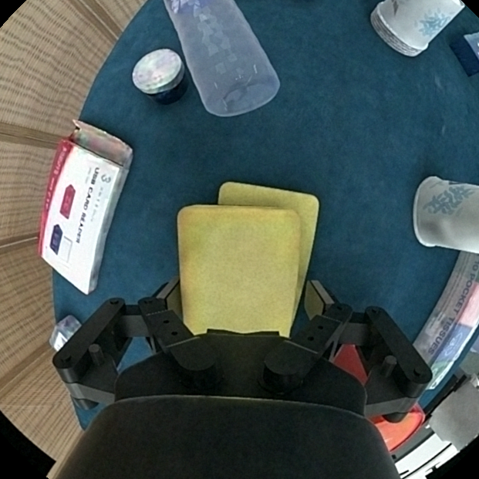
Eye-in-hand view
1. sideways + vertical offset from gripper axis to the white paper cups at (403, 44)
0.169 m right; 0.243 m up.
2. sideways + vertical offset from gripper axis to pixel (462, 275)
0.265 m right; 0.016 m down.
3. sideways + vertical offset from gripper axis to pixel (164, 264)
0.073 m left; 0.006 m up.
